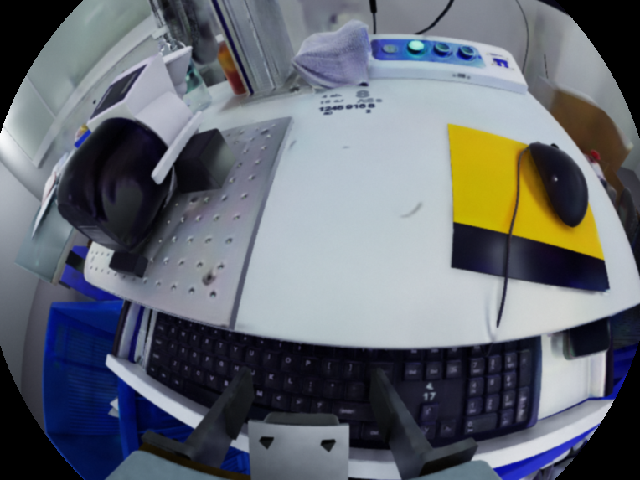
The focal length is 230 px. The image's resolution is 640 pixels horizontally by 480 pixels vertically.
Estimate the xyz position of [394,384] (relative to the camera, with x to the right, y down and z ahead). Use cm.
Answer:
(6.4, 12.4, 16.5)

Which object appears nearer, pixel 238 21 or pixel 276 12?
pixel 238 21

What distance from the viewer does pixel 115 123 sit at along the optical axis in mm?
141

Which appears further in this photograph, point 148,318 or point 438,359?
point 148,318

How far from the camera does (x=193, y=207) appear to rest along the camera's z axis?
22.6 cm

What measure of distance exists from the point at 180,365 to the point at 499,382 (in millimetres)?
324

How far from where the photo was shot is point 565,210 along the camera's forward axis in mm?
127

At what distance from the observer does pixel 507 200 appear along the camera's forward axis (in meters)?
0.161

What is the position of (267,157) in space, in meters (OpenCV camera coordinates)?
(-0.057, -0.091, 0.239)

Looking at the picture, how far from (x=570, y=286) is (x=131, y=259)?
41.5cm

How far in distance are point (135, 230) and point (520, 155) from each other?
0.413m

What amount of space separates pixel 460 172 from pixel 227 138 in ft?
0.957

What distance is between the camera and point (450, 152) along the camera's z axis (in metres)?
0.202

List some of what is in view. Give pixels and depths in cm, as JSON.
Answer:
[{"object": "light purple cloth", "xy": [313, 62], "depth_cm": 27.6}, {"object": "white button control box", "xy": [434, 65], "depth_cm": 28.1}]

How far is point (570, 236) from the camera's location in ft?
0.414

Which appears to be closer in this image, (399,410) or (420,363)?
(399,410)

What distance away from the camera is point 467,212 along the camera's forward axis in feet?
0.540

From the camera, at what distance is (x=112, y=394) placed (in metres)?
0.565
